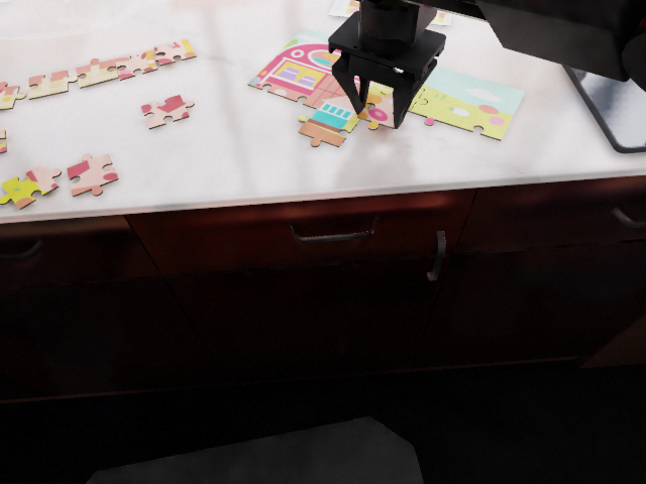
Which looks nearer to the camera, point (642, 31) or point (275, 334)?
point (642, 31)

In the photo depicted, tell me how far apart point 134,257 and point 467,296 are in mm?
519

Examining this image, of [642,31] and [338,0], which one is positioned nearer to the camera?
[642,31]

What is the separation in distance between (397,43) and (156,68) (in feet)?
1.17

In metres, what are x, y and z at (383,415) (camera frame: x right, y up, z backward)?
(0.138, -0.401, -1.078)

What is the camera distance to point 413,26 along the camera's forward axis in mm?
409

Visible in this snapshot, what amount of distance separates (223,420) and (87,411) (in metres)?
0.33

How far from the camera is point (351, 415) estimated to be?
1.08m

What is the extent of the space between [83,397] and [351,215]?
91.9 cm

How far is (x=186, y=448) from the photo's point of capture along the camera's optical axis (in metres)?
1.05

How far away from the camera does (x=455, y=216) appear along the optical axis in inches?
23.13

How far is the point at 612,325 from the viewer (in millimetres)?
923

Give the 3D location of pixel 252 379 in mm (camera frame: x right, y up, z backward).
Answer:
(-157, -307, -1041)

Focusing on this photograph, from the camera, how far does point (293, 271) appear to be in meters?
0.67

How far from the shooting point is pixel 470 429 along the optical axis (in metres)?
1.06

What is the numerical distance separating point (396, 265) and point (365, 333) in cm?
23.8

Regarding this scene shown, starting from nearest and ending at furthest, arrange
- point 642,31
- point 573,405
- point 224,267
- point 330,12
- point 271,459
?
point 642,31 → point 224,267 → point 330,12 → point 271,459 → point 573,405

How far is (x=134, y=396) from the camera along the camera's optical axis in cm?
111.8

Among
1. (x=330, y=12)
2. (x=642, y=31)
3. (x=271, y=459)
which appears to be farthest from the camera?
(x=271, y=459)

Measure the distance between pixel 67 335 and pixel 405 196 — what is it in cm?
62.1

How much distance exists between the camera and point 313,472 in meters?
0.79

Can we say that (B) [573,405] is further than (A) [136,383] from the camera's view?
Yes

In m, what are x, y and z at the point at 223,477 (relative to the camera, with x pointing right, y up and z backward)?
(-0.168, -0.398, -0.787)
